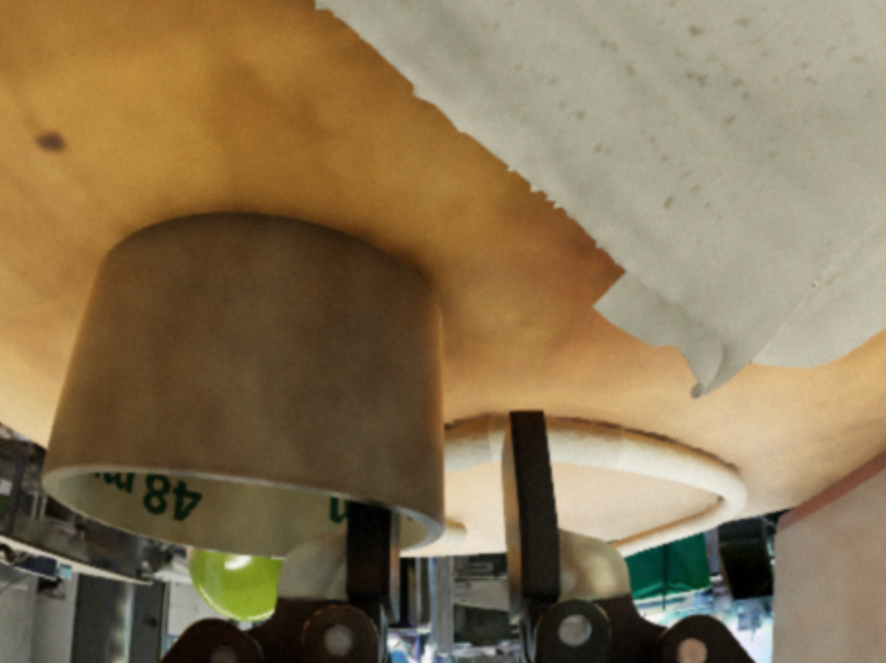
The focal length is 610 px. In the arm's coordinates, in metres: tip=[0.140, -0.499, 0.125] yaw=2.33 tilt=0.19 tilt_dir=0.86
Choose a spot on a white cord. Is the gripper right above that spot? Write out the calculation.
White cord: pixel (721, 481)
Spot straight below the gripper: (448, 311)
Gap right in the image ~ 0.127 m
Gap up in the image ~ -0.141 m
Image right, in the arm's axes = (cos(yaw), sin(yaw)) = (cos(2.33), sin(2.33)) = (-0.688, 0.725)
Image up, in the arm's axes = (-sin(yaw), cos(yaw)) = (-0.725, -0.688)
Move = gap right * image right + gap up * image up = 0.127 * (-0.688, 0.725) + (-0.141) * (-0.725, -0.688) = (0.015, 0.189) m
Goal = tip + move = (0.140, -0.499) + (0.015, 0.189) = (0.155, -0.310) m
Length of the move = sqrt(0.015**2 + 0.189**2) = 0.190 m
Lined up (within 0.02 m)? 0.190 >= 0.02, so no
